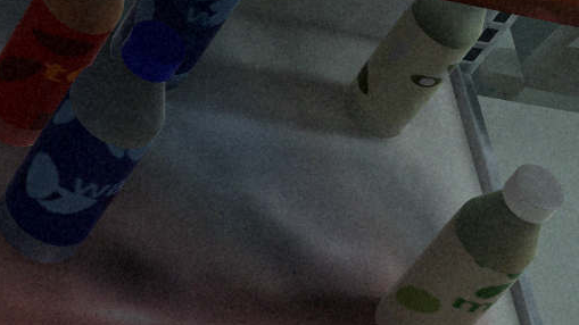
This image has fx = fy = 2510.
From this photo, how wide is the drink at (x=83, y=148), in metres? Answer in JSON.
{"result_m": 0.07}

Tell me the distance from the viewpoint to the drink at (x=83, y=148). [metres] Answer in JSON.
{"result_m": 1.71}

